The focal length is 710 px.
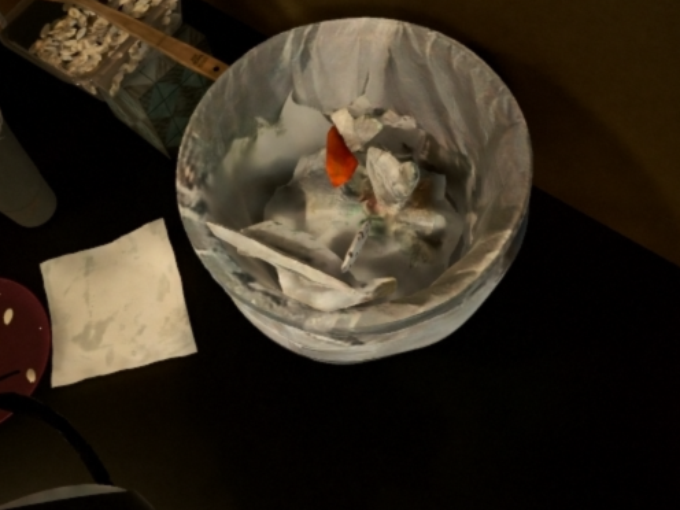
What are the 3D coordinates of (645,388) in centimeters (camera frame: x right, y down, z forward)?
(31.4, 13.8, 74.0)

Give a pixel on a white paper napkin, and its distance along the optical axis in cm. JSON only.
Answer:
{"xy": [103, 292], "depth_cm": 83.6}

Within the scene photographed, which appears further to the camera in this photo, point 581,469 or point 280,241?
point 581,469

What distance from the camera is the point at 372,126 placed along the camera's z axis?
24.89 inches

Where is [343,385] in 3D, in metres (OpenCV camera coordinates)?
(0.004, 0.141, 0.768)

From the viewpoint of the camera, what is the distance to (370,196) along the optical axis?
656 millimetres

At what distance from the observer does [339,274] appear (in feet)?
1.745

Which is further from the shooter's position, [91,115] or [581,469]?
[91,115]

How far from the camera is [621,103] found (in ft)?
2.111

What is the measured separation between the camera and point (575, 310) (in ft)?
2.557

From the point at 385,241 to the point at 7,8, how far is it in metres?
1.478

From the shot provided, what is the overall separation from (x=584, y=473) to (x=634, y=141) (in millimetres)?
327

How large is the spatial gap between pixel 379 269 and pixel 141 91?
35.7 centimetres

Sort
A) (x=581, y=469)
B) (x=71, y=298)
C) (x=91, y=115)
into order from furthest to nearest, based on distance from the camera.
1. (x=91, y=115)
2. (x=71, y=298)
3. (x=581, y=469)

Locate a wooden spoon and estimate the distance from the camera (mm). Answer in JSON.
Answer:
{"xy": [204, 65], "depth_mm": 700}

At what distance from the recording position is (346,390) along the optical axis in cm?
76.6

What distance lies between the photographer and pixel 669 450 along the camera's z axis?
714 mm

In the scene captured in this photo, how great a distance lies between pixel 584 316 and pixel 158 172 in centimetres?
53.7

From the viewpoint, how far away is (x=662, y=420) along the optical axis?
2.381ft
